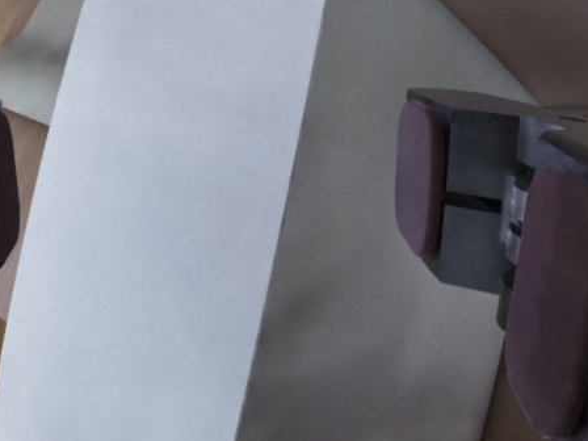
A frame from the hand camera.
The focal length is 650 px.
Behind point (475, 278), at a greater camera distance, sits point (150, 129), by 0.093 meters.
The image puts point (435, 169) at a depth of 0.118 meters.
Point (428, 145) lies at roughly 0.120 meters from the camera.
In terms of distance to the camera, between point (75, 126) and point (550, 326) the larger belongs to point (75, 126).
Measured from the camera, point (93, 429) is 0.195 meters away.
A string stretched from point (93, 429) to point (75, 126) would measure 0.122 meters.
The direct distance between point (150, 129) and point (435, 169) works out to 0.120 meters.
